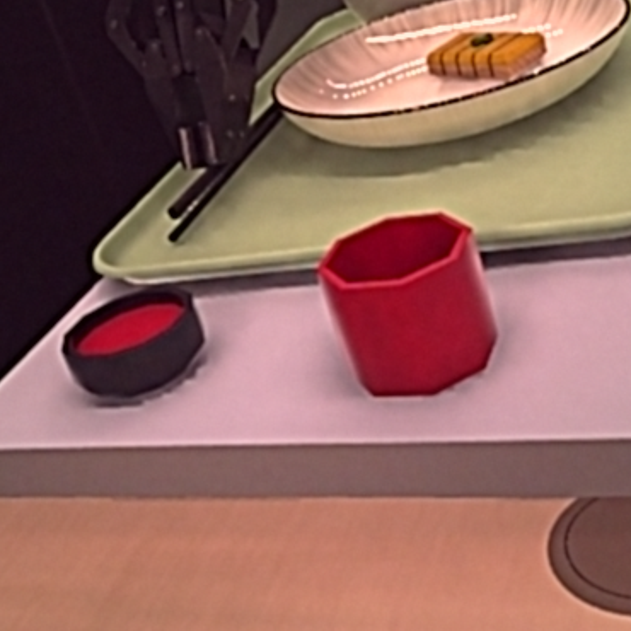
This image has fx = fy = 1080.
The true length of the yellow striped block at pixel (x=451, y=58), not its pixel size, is 6.0 centimeters.
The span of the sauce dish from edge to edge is 5.0 centimeters.
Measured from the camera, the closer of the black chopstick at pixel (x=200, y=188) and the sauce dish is the sauce dish.
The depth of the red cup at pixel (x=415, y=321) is 32.1 centimeters.
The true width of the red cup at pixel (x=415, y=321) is 5.0 centimeters.
